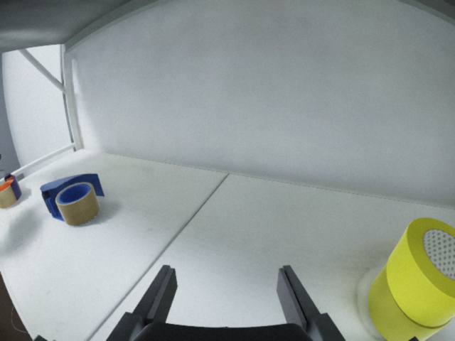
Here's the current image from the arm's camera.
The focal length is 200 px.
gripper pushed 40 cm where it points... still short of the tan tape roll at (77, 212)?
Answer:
no
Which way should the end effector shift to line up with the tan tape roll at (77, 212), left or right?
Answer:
left
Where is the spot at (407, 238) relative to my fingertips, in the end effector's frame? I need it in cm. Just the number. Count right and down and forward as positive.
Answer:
[+18, +1, +3]
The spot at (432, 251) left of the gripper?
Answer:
no
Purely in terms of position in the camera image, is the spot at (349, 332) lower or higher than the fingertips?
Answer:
lower
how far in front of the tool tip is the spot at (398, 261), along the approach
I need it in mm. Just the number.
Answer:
28
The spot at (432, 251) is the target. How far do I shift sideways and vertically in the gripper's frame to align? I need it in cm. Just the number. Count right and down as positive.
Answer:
[+25, +4]
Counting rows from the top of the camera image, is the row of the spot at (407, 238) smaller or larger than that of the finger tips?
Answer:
smaller
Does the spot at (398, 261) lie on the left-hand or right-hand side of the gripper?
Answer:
right
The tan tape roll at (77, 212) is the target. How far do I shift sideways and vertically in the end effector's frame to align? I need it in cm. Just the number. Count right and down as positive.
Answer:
[-26, +3]
